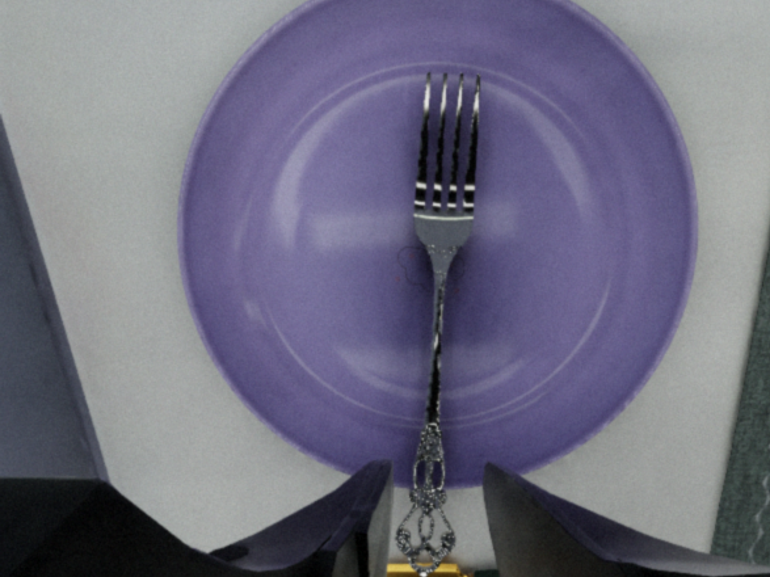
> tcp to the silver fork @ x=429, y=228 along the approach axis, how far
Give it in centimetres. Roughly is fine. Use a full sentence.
Only counting the approach direction, the silver fork @ x=429, y=228 is forward of the fingertip plane by 7 cm.
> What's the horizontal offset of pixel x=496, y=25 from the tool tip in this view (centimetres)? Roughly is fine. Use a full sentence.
The left/right gap between the gripper fingers and pixel x=496, y=25 measures 2 cm to the right.
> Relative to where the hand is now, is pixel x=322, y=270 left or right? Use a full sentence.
To bring the tool in line with pixel x=322, y=270, nudge it left.
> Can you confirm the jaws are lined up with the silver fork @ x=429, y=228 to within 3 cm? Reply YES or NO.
NO
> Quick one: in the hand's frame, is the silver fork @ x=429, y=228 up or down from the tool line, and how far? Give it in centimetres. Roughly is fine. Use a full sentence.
The up/down move of the end effector in its own frame that lines it up with the silver fork @ x=429, y=228 is 6 cm up.
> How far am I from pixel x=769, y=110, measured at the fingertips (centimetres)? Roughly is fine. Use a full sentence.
From the end effector fingertips to pixel x=769, y=110 it is 20 cm.
